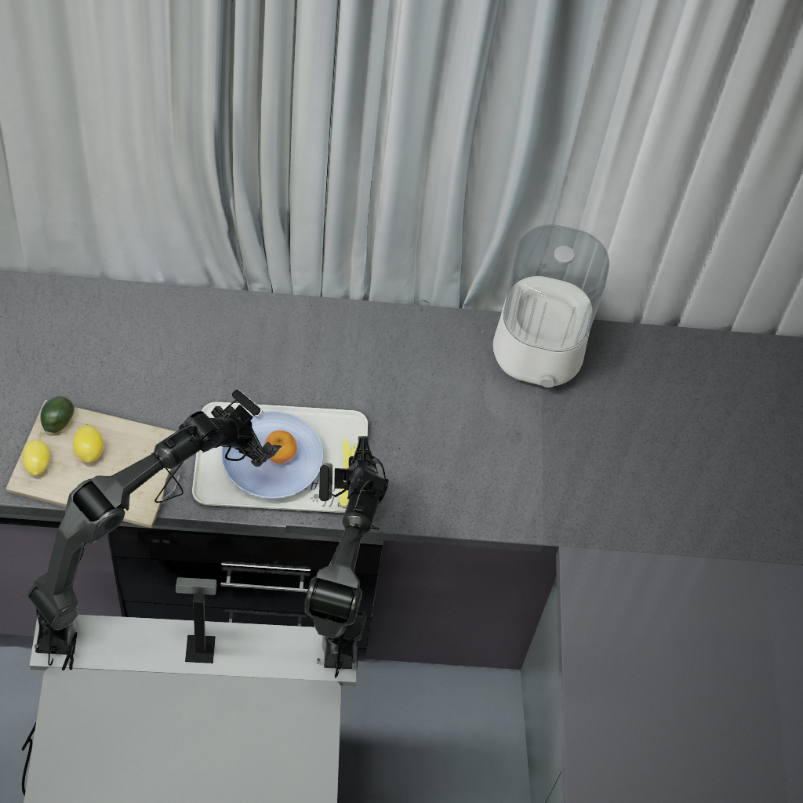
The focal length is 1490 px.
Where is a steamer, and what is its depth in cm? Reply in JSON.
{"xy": [514, 362], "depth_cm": 335.0}
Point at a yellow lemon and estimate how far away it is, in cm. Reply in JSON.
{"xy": [86, 437], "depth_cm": 316.4}
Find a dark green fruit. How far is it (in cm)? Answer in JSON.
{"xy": [53, 423], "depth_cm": 319.6}
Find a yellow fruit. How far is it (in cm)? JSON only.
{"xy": [36, 463], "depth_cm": 313.8}
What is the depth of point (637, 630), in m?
3.115
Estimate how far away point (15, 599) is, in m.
3.562
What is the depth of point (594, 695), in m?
3.028
